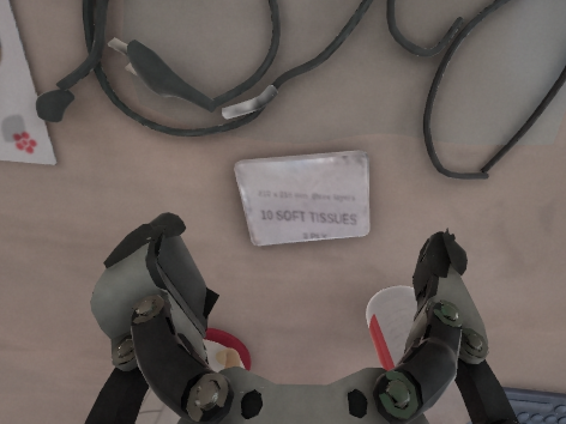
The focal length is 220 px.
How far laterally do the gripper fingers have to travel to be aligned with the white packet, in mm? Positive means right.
-6
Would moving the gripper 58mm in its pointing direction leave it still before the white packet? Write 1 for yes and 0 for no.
0
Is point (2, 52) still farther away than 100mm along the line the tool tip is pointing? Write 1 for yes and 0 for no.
0
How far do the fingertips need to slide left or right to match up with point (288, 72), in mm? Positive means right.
-12
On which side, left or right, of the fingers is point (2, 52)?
left
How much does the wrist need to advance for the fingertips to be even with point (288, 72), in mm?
65
